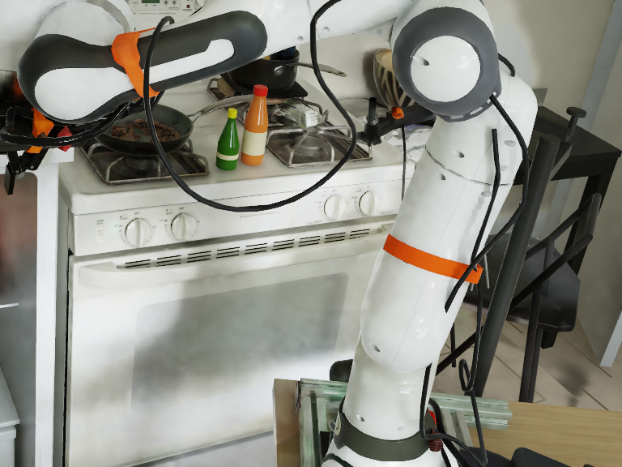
What is the depth value of the grate near (93, 167), in centimeters?
173 cm.
What distance separates the scrubbing brush near (294, 115) from the camera, in centimeters?
197 cm.
How far does the sauce bottle near (249, 156) lie from the point of view of this shot, in centimeters?
185 cm.
distance camera the black folding chair near (547, 286)
(in centimeters)
258 cm.
Estimate how far from the lens point (468, 159) is. (in centimeters)
98 cm.
What's the camera depth reading for point (176, 18), in centimeters?
211 cm.
